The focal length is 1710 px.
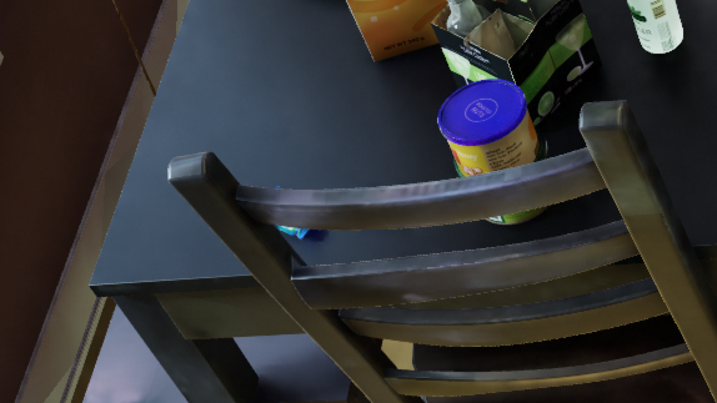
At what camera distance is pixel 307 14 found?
2.033m

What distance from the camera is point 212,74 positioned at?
2020 millimetres

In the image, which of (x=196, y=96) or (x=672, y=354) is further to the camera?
(x=196, y=96)

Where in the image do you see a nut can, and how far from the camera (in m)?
[507,135], 1.623 m

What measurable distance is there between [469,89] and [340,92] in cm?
28.0

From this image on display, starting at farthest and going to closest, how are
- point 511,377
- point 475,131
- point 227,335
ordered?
point 227,335
point 511,377
point 475,131

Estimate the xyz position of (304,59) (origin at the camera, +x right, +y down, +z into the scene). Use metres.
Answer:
(-0.063, -0.165, 1.982)

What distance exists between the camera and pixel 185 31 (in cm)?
209.0

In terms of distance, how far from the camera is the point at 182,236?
6.098 feet

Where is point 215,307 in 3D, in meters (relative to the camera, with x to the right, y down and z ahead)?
(-0.155, 0.115, 1.861)

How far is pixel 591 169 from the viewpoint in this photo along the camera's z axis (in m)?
1.423

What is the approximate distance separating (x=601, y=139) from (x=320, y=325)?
0.466m

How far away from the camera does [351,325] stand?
5.730 ft

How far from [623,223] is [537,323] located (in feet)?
0.600

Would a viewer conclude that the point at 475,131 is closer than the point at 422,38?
Yes

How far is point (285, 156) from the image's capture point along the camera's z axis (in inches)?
74.26

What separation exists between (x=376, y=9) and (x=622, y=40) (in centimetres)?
27.3

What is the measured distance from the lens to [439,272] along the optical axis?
1.578 m
